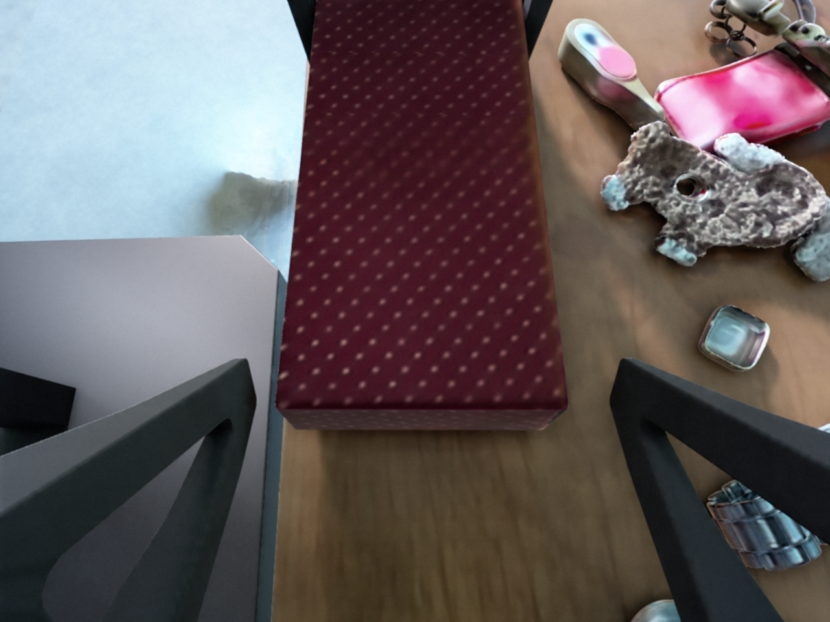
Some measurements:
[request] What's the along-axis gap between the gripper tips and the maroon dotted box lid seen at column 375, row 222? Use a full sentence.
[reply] In the gripper's forward direction, the gap from the tips to the maroon dotted box lid seen at column 375, row 222 measures 2.6 cm.
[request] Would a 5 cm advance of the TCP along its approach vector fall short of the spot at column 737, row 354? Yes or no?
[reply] no
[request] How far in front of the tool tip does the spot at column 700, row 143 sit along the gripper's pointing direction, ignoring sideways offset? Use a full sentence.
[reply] Ignoring sideways offset, the spot at column 700, row 143 is ahead of the fingertips along the gripper's axis by 8.9 cm.
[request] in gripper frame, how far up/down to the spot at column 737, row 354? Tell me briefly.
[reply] It's 1.5 cm down.
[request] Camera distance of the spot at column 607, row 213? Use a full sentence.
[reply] From where the picture was taken, the spot at column 607, row 213 is about 16.4 cm away.
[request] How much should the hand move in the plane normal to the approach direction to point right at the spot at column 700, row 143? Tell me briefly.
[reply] Shift 10.1 cm right and 3.9 cm up.
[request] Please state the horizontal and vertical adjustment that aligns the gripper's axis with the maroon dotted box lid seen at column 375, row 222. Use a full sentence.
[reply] You point straight at the maroon dotted box lid seen at column 375, row 222 after moving 1.5 cm left and 3.0 cm up.
